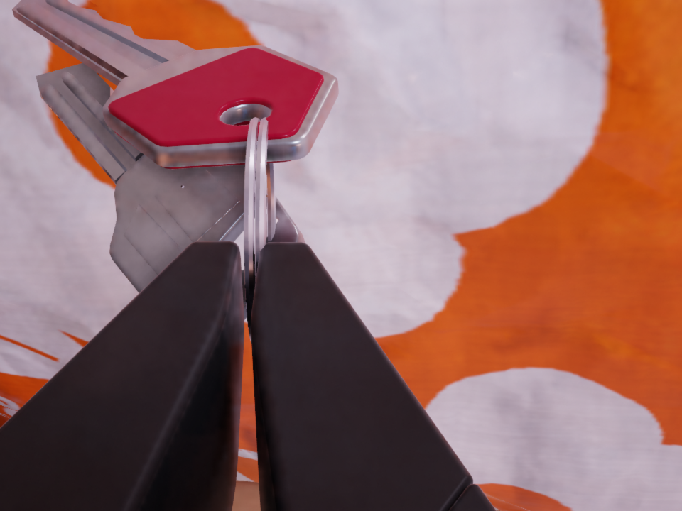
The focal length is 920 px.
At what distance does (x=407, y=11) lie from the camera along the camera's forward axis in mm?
167

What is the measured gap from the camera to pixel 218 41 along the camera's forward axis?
0.17 meters

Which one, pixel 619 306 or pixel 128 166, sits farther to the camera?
pixel 619 306

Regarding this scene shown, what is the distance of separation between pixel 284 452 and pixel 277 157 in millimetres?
37

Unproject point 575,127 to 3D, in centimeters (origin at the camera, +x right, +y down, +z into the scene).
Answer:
(4.5, -2.4, 17.6)

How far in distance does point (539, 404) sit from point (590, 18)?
11.5cm

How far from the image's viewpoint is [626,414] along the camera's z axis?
0.24m

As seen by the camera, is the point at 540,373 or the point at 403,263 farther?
the point at 540,373

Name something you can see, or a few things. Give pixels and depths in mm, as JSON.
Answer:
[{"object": "keys", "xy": [206, 140], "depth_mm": 82}]

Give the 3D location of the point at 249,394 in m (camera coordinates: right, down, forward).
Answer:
(-0.026, 0.040, 0.265)

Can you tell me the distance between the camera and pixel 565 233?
19.3 cm

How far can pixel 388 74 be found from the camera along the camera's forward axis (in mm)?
169

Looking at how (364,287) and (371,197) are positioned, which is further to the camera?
(364,287)

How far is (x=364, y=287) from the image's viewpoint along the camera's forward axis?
21.8cm

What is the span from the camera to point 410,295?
8.61 inches

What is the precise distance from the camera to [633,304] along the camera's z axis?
209 mm

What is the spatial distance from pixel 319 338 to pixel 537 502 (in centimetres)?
24.0
